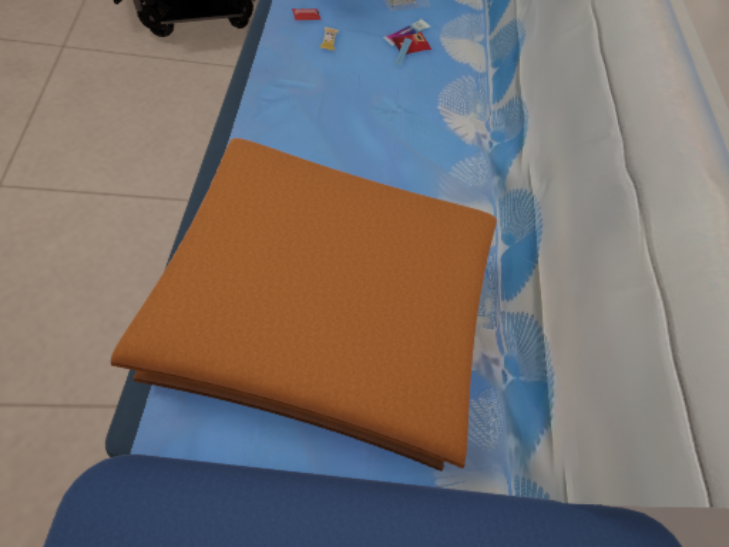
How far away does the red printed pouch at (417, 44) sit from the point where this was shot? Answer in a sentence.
Its depth is about 121.1 centimeters.
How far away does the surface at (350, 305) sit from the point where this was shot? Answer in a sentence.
Its depth is about 61.8 centimeters.
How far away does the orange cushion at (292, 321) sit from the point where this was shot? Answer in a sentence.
Its depth is about 59.5 centimeters.
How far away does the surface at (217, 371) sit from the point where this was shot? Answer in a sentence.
Its depth is about 56.3 centimeters.
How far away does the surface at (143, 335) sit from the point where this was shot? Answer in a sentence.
Its depth is about 56.5 centimeters.
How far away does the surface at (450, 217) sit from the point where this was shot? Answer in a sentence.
Its depth is about 71.7 centimeters.
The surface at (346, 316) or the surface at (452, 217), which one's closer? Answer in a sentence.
Pretty sure it's the surface at (346, 316).
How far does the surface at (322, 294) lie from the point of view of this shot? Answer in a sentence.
That's 61.9 centimeters.
